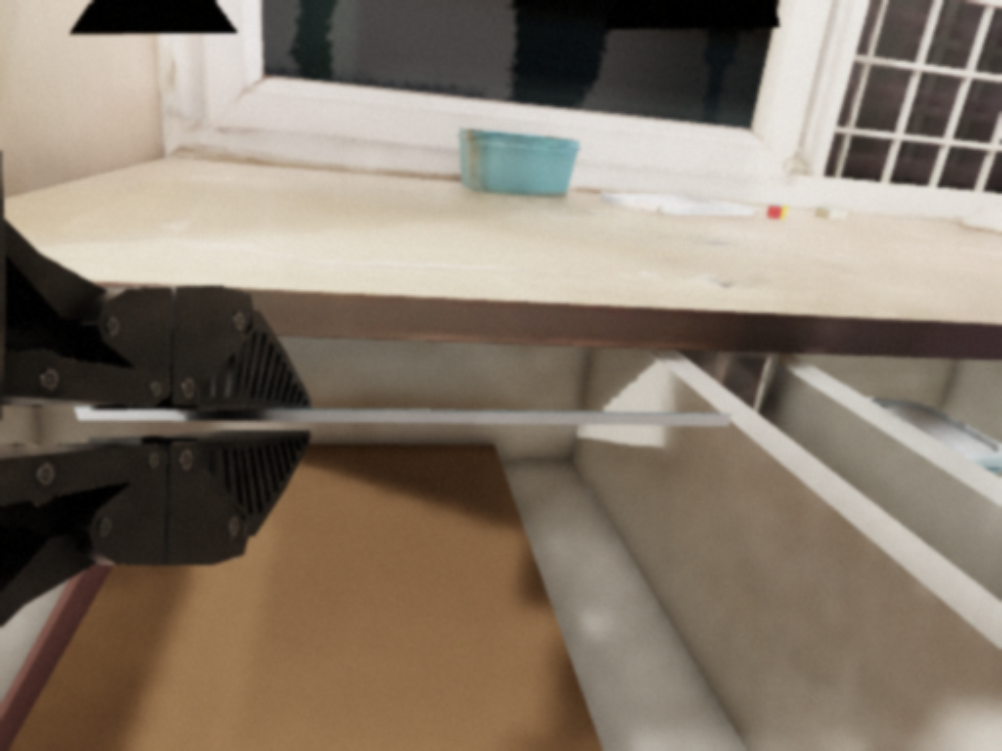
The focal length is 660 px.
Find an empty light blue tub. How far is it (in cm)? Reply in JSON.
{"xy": [500, 175], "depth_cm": 74.2}
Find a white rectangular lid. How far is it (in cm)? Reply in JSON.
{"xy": [713, 204], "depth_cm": 86.2}
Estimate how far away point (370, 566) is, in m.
0.325
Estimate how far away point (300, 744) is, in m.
0.232
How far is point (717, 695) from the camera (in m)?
0.288
